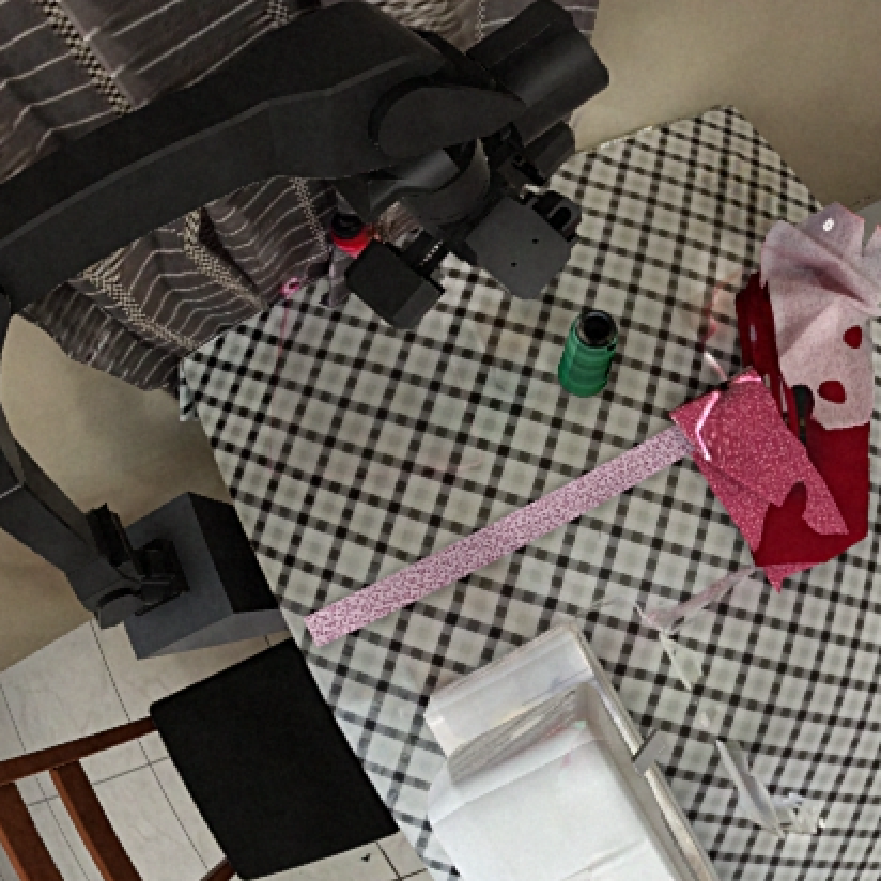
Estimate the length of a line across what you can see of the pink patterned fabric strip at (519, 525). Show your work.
Physical span ≈ 40.8 cm
Edges: (311, 634), (688, 438)
Apparent span = √((688 − 311)² + (634 − 438)²) = 425 px
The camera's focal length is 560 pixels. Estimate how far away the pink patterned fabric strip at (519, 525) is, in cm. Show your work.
Distance = focal length × physical span / apparent span = 560 × 40.8 / 425 = 53.8 cm
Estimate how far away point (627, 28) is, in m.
0.44
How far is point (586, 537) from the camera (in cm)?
51.1
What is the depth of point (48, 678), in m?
1.25
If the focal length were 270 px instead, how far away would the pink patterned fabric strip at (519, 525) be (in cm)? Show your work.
Distance = focal length × physical span / apparent span = 270 × 40.8 / 425 = 25.9 cm
